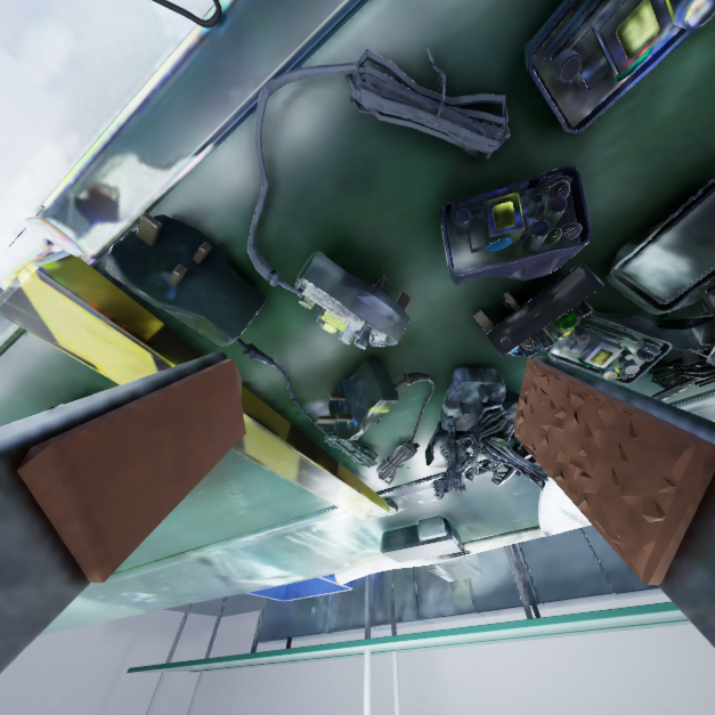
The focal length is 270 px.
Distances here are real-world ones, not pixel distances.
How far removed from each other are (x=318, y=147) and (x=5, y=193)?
178 millimetres

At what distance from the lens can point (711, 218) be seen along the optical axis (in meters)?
0.138

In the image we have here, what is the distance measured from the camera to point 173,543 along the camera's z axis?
564mm

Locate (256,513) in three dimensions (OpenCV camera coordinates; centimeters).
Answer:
(-16.2, 27.3, 47.2)

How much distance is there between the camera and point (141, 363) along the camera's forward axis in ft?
0.745

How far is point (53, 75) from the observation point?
15.6cm

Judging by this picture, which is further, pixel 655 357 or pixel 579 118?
pixel 655 357

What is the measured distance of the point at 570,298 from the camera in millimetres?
160

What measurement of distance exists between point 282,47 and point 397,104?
0.058 m

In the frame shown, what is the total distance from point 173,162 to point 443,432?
291 mm

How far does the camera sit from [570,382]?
0.056 m

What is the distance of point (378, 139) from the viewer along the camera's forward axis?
0.531 ft

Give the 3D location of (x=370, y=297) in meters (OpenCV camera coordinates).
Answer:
(0.011, -0.033, 0.167)

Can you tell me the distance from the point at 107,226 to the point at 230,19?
131 mm

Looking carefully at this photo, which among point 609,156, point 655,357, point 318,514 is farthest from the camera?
point 318,514

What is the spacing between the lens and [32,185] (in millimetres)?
185

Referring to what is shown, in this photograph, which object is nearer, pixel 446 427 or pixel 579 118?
pixel 579 118
